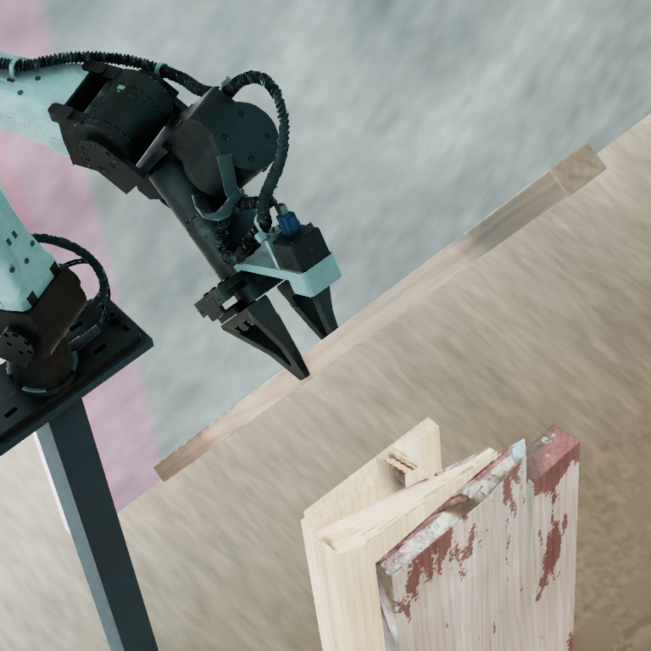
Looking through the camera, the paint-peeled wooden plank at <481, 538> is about 2.31 metres away.
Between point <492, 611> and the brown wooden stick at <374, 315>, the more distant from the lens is point <492, 611>.
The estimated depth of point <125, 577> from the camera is 2.34 metres.
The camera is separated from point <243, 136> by 1.57 metres.
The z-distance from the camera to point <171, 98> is 1.64 metres.
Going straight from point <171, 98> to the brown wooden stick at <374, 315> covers 0.28 metres.
